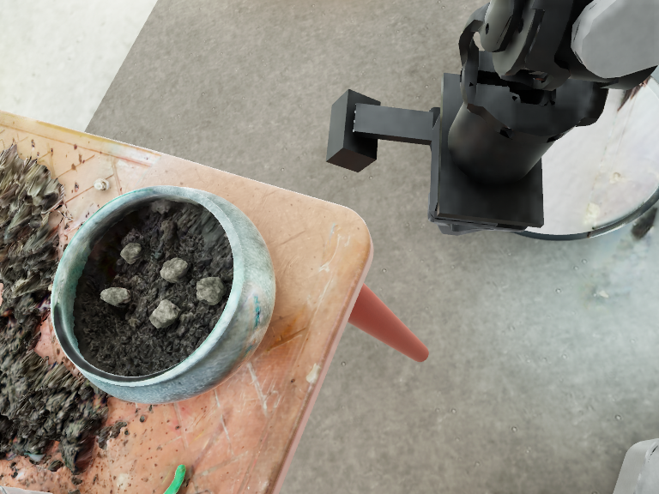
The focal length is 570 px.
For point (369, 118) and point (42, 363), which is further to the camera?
point (42, 363)

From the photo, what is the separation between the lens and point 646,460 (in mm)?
920

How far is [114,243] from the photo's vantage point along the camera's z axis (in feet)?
2.279

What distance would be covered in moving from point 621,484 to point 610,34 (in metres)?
1.046

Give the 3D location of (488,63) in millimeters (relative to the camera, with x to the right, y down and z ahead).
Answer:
(85, -98, 305)

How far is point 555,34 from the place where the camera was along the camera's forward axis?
22.6cm

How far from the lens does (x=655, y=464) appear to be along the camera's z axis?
3.000 feet

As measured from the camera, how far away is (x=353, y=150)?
0.345 metres

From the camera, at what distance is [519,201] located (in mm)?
352

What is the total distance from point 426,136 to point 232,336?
31.5cm

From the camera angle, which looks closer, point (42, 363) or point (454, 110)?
point (454, 110)

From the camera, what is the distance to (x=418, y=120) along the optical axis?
349 millimetres

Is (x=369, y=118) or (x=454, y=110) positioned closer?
(x=369, y=118)

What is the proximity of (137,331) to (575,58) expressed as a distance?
0.549 meters

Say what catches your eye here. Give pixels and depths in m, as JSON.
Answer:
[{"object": "teal pot", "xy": [93, 342], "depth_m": 0.655}]

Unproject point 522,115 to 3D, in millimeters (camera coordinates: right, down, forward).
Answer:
(100, -68, 296)

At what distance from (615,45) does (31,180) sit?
80.0cm

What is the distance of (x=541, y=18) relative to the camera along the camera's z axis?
22.5 centimetres
